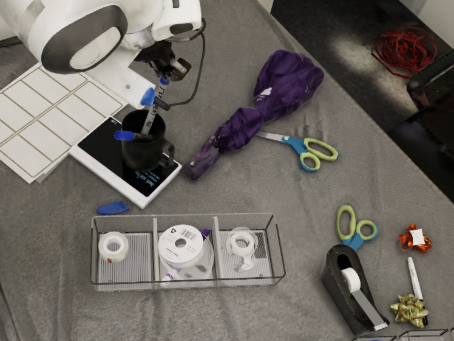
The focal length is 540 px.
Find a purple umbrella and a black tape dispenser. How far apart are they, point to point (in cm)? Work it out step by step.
Purple umbrella: at (275, 91), depth ≈ 117.0 cm
Black tape dispenser: at (357, 312), depth ≈ 93.2 cm
Gap in the image plane ≈ 42.8 cm
Depth gap = 117.0 - 93.2 = 23.8 cm
Distance = √(gap in the image plane² + depth gap²) = √(42.8² + 23.8²) = 49.0 cm
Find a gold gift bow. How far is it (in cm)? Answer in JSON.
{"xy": [414, 310], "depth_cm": 97.0}
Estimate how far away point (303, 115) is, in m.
1.230
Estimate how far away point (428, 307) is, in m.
1.003
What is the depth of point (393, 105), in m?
2.287
